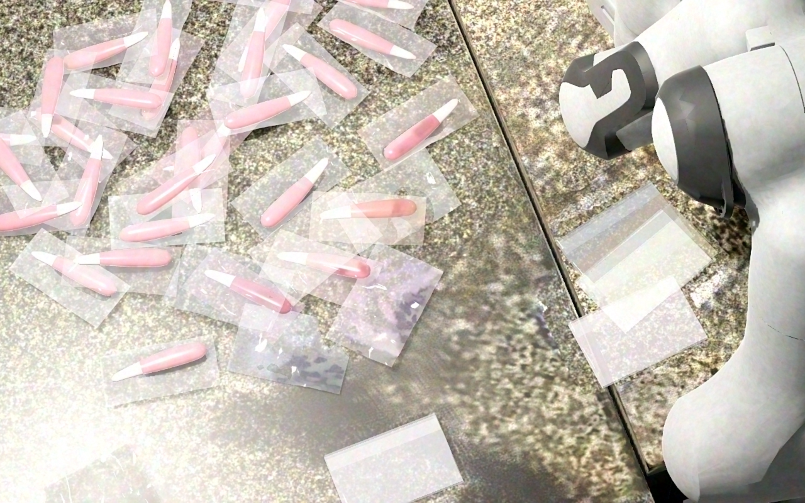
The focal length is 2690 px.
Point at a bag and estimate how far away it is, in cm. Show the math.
Location: (326, 239)
Edges: (270, 278), (356, 211)
Apparent size = sqrt((356 - 270)^2 + (278 - 211)^2) = 109 px
True size ≈ 11.4 cm
Depth = focal length * true size / apparent size = 2690 * 11.4 / 109 = 281.3 cm
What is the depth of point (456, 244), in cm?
276.4
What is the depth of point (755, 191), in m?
2.10
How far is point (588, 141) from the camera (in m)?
2.48
